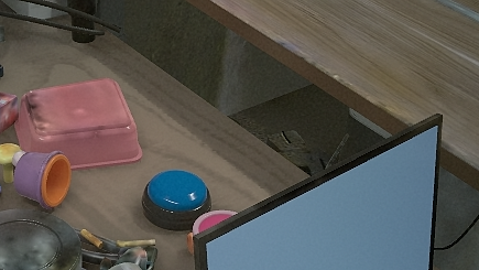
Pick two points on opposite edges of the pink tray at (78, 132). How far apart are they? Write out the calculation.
Real size ≈ 16.0 cm
Edges: (17, 137), (133, 118)
Apparent size = √((133 - 17)² + (137 - 118)²) = 118 px
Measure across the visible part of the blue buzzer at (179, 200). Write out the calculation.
Real size ≈ 8.4 cm
Edges: (140, 200), (211, 200)
Apparent size = 211 - 140 = 71 px
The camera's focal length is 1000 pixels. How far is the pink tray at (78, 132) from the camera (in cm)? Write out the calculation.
Depth = focal length · real size / apparent size = 1000 · 16.0 / 118 = 135.6 cm
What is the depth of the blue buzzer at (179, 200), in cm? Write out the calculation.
Depth = focal length · real size / apparent size = 1000 · 8.4 / 71 = 118.3 cm
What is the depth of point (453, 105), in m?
1.160
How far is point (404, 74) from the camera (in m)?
1.210
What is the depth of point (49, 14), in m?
1.583
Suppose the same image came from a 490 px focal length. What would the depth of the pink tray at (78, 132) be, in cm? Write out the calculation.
Depth = focal length · real size / apparent size = 490 · 16.0 / 118 = 66.4 cm
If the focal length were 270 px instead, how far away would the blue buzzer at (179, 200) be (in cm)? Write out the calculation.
Depth = focal length · real size / apparent size = 270 · 8.4 / 71 = 31.9 cm
